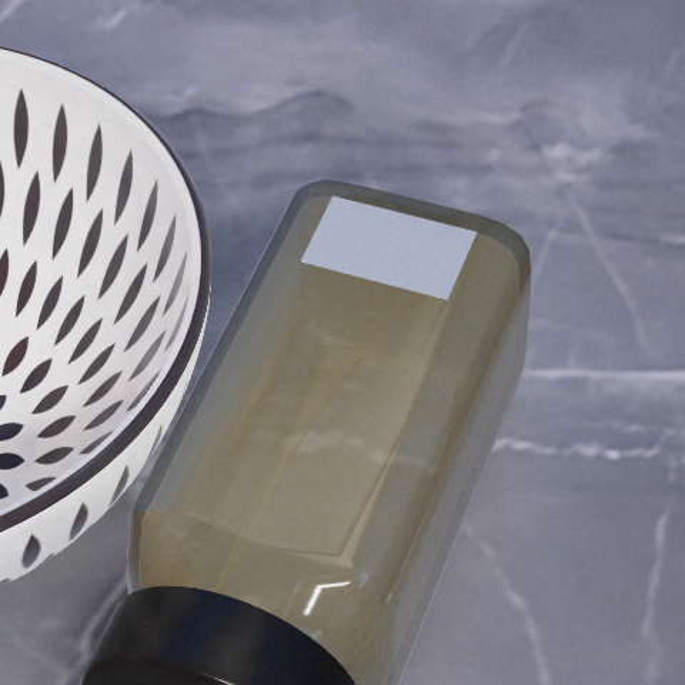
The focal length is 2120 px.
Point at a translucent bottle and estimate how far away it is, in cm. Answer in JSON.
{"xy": [301, 478], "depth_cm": 33.1}
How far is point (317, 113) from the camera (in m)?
0.45
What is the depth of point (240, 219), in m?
0.43
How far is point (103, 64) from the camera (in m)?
0.46
